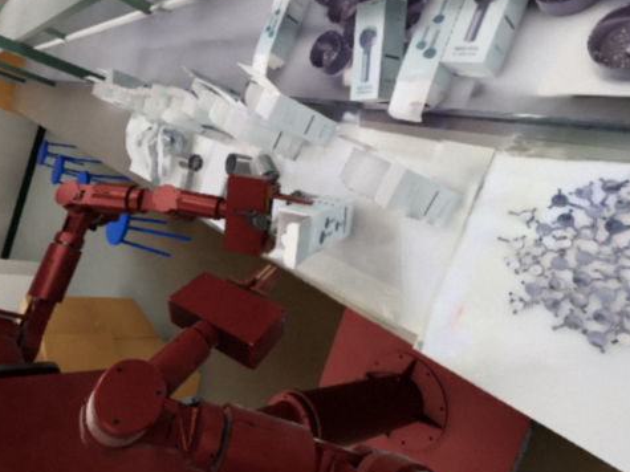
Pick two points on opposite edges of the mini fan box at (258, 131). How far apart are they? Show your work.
Real size: about 21.8 cm
Endpoints: (217, 108), (298, 155)
Apparent size = sqrt((298 - 217)^2 + (155 - 108)^2) = 94 px
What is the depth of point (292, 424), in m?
0.403
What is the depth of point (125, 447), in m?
0.340
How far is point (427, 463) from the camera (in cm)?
104.0
